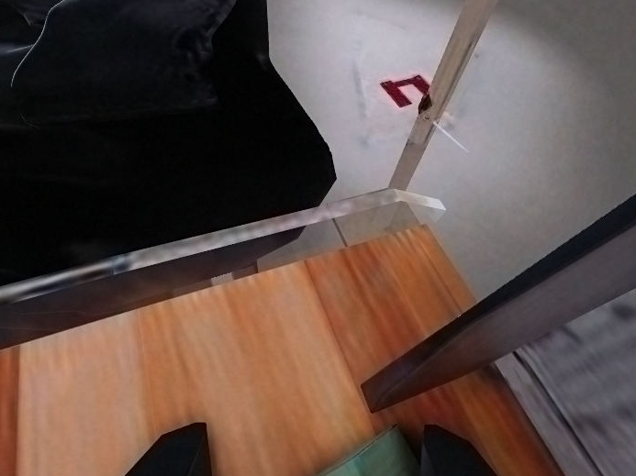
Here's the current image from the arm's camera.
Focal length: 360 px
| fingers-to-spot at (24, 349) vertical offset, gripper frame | up by 18 mm |
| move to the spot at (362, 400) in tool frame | right by 14 mm; up by 0 mm; forward by 21 mm |
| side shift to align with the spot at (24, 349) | left by 89 mm |
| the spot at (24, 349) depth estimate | 111 mm |
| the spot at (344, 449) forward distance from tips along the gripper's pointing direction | 11 mm |
